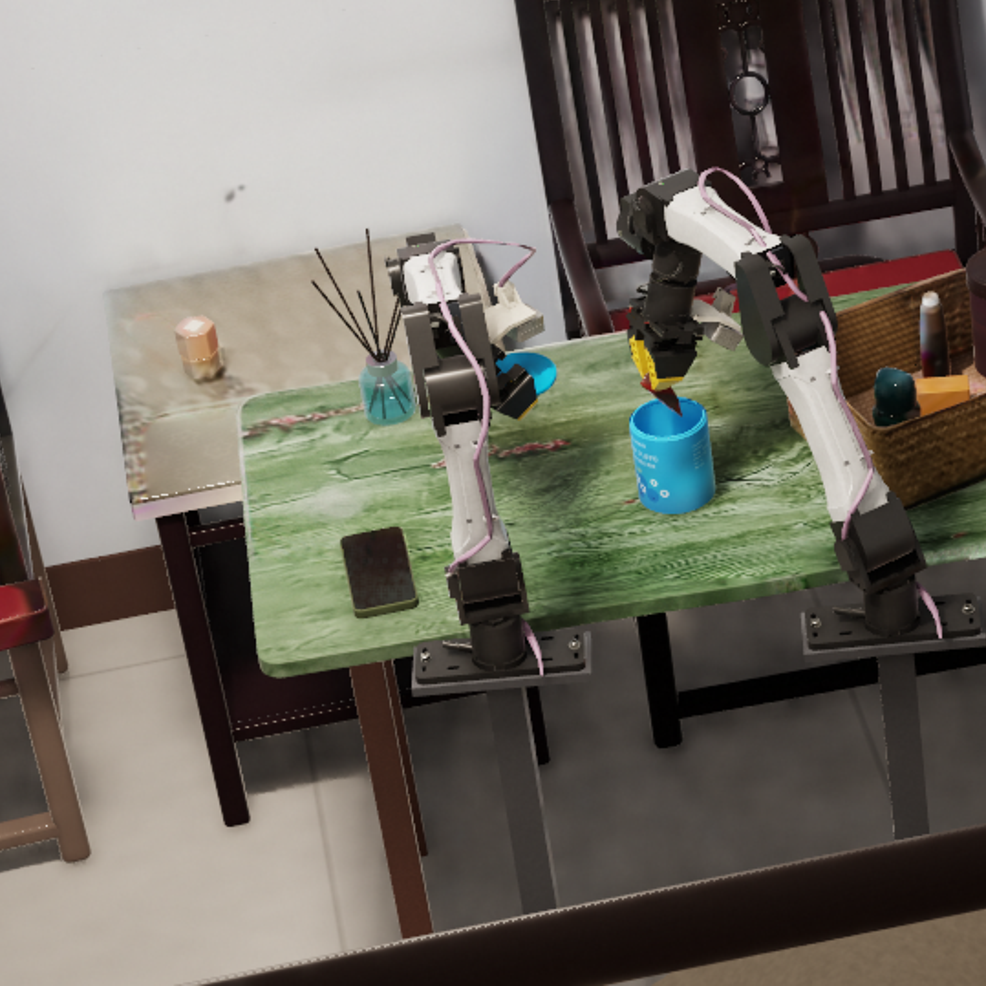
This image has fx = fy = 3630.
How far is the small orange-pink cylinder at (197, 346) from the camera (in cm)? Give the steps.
Real span ≈ 9.0 cm
Edges: (192, 316), (204, 378)
Span in pixels = √((204 − 192)² + (378 − 316)²) = 63 px
Distance from the camera = focal length × real span / span in pixels = 3630 × 9.0 / 63 = 518.6 cm
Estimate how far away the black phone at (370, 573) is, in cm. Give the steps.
Real span ≈ 7.9 cm
Edges: (347, 578), (411, 565)
Span in pixels = √((411 − 347)² + (578 − 565)²) = 65 px
Distance from the camera = focal length × real span / span in pixels = 3630 × 7.9 / 65 = 441.2 cm
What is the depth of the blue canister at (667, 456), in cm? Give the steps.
Real span ≈ 9.4 cm
Edges: (635, 460), (711, 451)
Span in pixels = √((711 − 635)² + (460 − 451)²) = 77 px
Distance from the camera = focal length × real span / span in pixels = 3630 × 9.4 / 77 = 443.1 cm
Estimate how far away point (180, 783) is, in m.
5.377
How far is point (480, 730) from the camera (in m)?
5.383
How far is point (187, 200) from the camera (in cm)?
536.8
